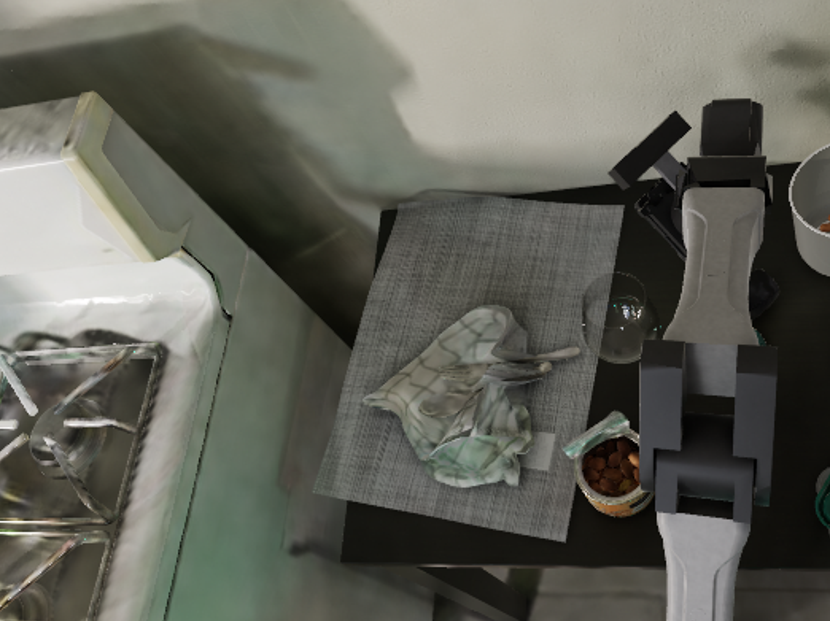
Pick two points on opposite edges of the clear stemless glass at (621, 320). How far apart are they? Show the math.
Actual span ~ 10.7 cm
Endpoints: (621, 271), (621, 363)
Span in the image = 363 - 271 = 92 px
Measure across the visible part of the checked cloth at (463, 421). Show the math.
Actual span ~ 18.3 cm
Endpoints: (420, 459), (535, 362)
Span in the image = sqrt((535 - 420)**2 + (459 - 362)**2) = 150 px
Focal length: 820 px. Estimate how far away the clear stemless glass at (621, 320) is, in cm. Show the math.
Depth = focal length * actual span / span in the image = 820 * 10.7 / 92 = 95.4 cm
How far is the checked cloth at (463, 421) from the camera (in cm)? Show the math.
Depth = focal length * actual span / span in the image = 820 * 18.3 / 150 = 100.0 cm
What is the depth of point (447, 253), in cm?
113.6
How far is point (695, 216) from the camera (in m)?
0.67
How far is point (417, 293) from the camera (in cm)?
112.0
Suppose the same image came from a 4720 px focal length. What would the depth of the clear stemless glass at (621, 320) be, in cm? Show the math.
Depth = focal length * actual span / span in the image = 4720 * 10.7 / 92 = 549.0 cm
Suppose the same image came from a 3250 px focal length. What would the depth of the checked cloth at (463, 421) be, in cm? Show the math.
Depth = focal length * actual span / span in the image = 3250 * 18.3 / 150 = 396.5 cm
